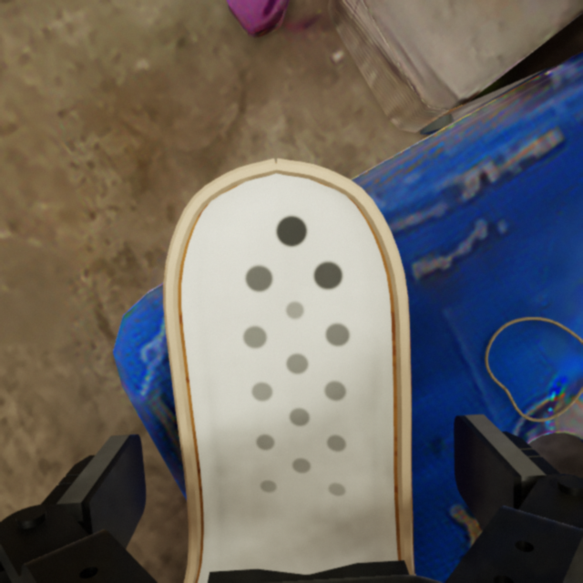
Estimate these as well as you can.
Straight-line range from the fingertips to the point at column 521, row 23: 27 cm.
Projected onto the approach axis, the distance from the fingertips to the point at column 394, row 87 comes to 19 cm.
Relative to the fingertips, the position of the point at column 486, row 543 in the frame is lower.
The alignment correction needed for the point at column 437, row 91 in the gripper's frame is 8 cm to the right and 14 cm up.
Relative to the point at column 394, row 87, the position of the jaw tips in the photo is lower.
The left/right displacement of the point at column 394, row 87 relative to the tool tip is 6 cm to the right.
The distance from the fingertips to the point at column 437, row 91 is 23 cm.
